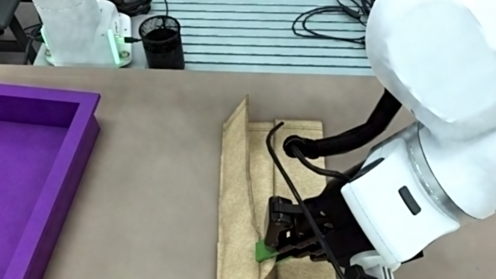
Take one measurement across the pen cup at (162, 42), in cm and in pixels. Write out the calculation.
Physical size ≈ 8.1 cm
Edges: (142, 45), (182, 41)
Size in pixels = √((182 - 142)² + (45 - 41)²) = 40 px
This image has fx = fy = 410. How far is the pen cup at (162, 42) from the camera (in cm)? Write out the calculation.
Distance = focal length · physical size / size in pixels = 410 · 8.1 / 40 = 83.0 cm
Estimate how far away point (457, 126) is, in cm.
25.4
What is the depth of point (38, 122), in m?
0.65
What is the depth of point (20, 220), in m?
0.57
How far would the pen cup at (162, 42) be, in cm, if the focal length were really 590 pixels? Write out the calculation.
Distance = focal length · physical size / size in pixels = 590 · 8.1 / 40 = 119.5 cm
